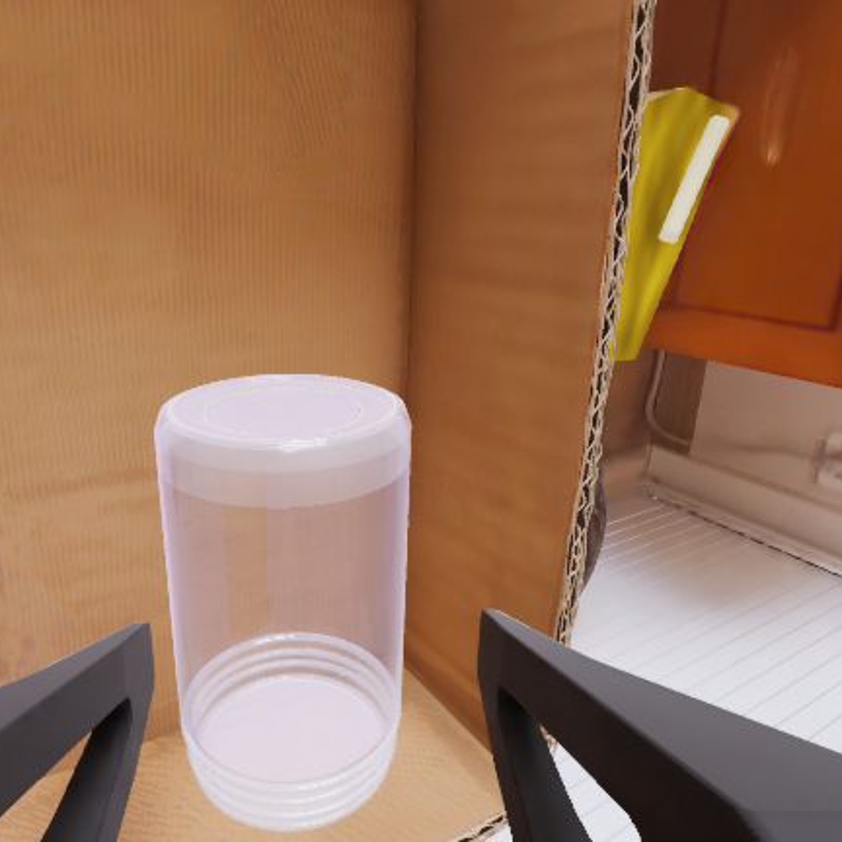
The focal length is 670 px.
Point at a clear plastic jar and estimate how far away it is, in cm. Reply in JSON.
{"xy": [303, 449], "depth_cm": 11.6}
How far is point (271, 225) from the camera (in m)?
0.154
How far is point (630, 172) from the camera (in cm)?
12.4
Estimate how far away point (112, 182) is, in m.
0.136
